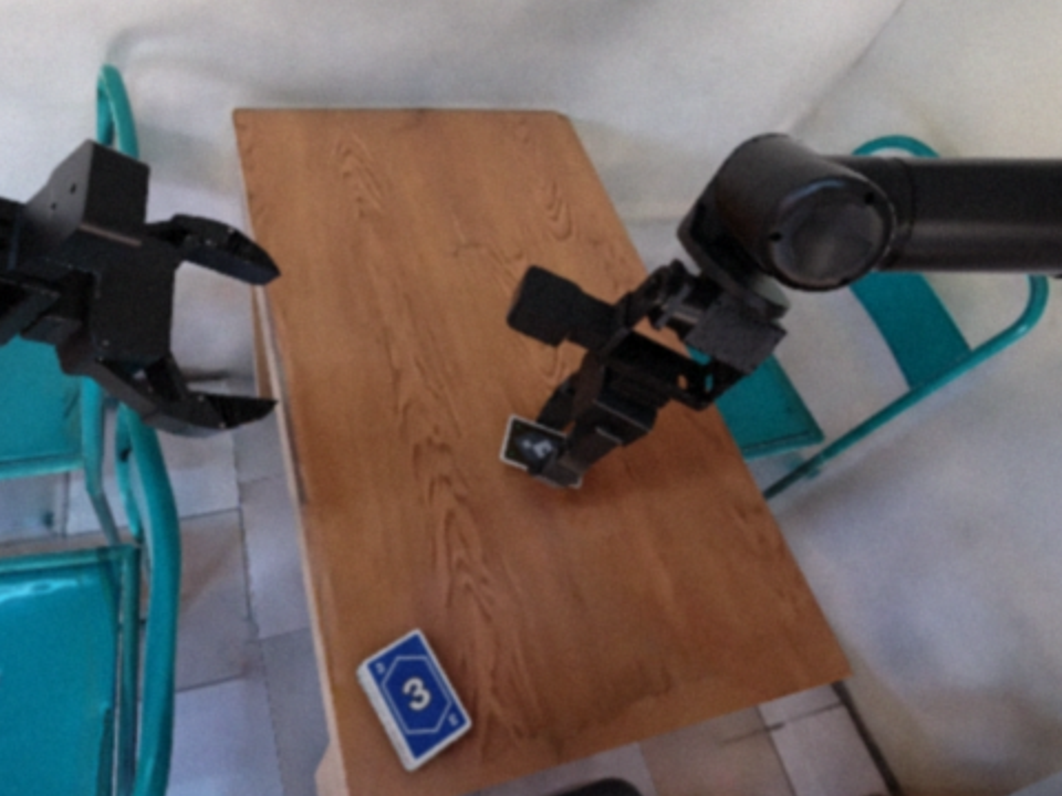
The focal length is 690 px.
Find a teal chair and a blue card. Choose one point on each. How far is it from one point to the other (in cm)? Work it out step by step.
Teal chair: at (917, 350), depth ≈ 102.8 cm
Blue card: at (417, 695), depth ≈ 53.9 cm
Offset across the image ≈ 77.0 cm
Depth offset = 102.8 - 53.9 = 48.9 cm
Total distance = √(offset across the image² + depth offset²) = √(77.0² + 48.9²) = 91.2 cm
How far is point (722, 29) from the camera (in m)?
1.024
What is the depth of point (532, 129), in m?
1.023
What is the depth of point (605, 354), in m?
0.518
